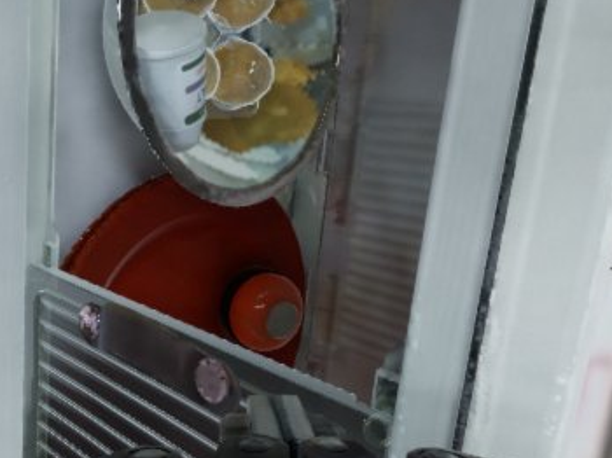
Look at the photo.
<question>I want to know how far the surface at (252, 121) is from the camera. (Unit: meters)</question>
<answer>around 0.409m</answer>
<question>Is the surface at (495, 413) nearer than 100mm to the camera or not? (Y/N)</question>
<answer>N</answer>
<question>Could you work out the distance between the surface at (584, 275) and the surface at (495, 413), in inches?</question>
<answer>around 1.5in</answer>
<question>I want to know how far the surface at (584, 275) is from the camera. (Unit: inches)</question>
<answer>around 5.1in</answer>
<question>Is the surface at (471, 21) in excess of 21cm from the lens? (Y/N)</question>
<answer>N</answer>
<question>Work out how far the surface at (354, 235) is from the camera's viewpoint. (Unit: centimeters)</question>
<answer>around 49.9cm</answer>
